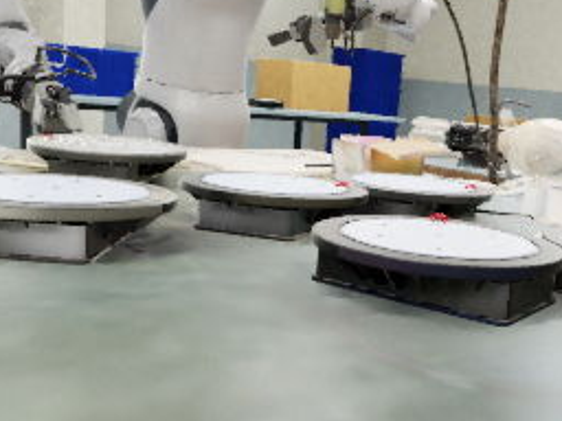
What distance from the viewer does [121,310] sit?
537 millimetres

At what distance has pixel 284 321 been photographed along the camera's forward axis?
53.0 cm

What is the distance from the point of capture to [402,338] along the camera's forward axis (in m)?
0.504

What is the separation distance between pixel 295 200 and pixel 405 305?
232 millimetres

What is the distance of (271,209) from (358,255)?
254mm

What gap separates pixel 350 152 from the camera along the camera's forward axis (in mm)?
1335

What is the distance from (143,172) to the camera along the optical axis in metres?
1.089

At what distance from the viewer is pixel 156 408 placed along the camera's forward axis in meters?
0.381

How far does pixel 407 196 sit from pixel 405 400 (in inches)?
20.25

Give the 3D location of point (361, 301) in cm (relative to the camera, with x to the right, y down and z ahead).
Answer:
(6.1, 6.9, 59.0)

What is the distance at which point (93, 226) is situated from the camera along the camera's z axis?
666mm

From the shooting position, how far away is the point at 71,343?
0.469 meters

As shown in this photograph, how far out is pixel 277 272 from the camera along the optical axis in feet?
2.181

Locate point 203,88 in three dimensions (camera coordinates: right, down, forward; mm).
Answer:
(-151, -246, 1692)

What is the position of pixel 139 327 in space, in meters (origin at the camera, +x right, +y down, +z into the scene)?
(-0.084, 0.073, 0.502)
